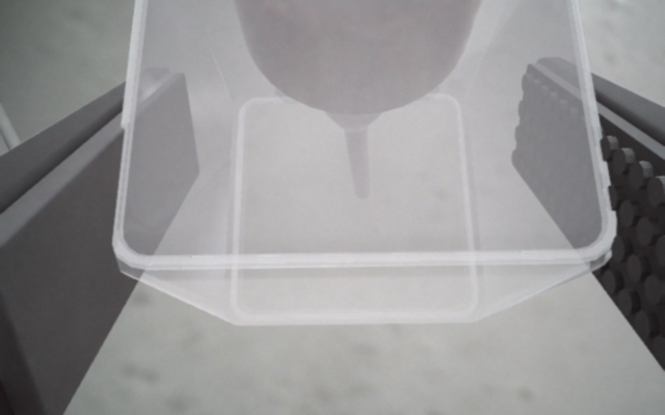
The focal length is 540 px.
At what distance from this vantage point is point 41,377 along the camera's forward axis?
50 mm

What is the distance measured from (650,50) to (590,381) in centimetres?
12.2

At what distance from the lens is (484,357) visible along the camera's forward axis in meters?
0.168

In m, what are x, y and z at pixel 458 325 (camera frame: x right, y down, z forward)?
(0.040, 0.037, 0.171)

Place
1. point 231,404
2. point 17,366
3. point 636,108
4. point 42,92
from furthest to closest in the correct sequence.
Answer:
point 42,92
point 231,404
point 636,108
point 17,366

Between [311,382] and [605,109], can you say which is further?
[311,382]

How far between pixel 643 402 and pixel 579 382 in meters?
0.019

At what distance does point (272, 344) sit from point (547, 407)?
0.282 ft

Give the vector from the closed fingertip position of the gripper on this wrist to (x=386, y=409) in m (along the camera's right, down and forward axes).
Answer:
(0.012, 0.081, 0.056)

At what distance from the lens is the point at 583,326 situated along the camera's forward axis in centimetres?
17.0

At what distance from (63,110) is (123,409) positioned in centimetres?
10.8

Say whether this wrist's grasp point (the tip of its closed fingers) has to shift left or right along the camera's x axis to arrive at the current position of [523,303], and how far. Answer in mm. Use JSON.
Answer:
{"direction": "right", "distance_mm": 57}

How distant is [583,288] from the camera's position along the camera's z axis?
174 mm

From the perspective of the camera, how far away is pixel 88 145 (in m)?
0.065

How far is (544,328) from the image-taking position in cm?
17.0

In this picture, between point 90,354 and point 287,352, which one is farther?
point 287,352

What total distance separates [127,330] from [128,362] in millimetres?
10

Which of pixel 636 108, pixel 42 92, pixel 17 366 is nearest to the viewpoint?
pixel 17 366

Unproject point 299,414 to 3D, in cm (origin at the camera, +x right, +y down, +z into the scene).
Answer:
(-1.0, 6.3, 16.5)

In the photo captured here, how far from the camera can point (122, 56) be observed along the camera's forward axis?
8.04 inches

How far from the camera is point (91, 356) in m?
0.060

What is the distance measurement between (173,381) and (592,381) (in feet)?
0.425

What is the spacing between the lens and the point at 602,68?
0.646 ft

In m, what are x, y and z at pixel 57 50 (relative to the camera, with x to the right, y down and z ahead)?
(-0.105, -0.060, 0.206)

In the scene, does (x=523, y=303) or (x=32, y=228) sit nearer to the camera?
(x=32, y=228)

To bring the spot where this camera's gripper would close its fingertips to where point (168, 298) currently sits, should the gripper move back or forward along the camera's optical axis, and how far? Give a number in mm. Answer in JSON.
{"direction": "forward", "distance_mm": 68}

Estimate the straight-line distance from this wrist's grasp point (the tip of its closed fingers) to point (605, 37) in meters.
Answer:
0.141
